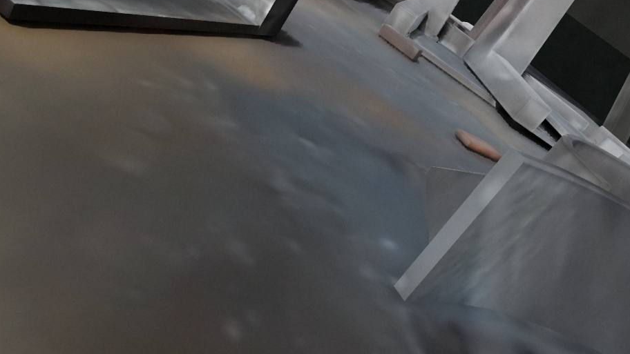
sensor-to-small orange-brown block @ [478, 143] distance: 24.3 cm.
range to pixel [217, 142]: 12.0 cm.
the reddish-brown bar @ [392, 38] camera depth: 34.4 cm.
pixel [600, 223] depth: 12.2 cm.
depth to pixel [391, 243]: 12.7 cm.
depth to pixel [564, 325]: 13.9 cm.
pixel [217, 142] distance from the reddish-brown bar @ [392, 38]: 24.4 cm.
